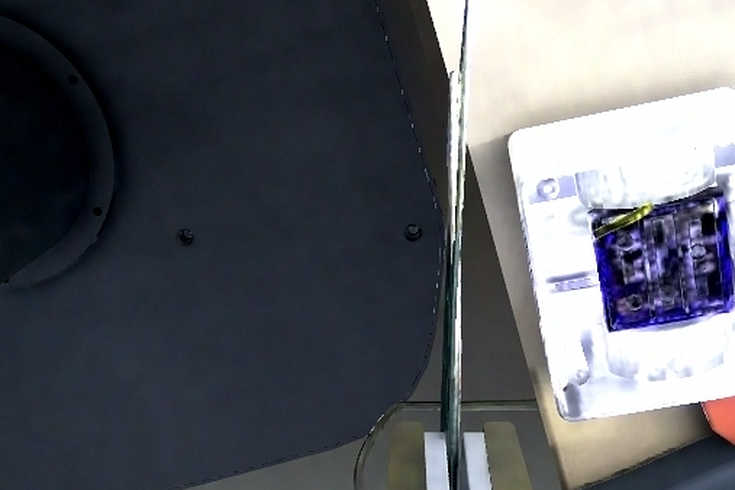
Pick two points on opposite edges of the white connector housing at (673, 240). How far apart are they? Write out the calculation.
Real size: about 9.5 cm
Opposite edges: (651, 103), (700, 401)
Size in pixels = sqrt((700 - 651)^2 + (401 - 103)^2) = 302 px
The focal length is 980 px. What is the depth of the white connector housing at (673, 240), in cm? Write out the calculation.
Depth = focal length * real size / size in pixels = 980 * 9.5 / 302 = 30.8 cm
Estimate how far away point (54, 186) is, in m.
0.615
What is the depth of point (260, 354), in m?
0.728
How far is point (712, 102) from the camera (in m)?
0.304
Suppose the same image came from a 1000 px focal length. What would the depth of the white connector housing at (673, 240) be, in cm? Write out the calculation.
Depth = focal length * real size / size in pixels = 1000 * 9.5 / 302 = 31.5 cm
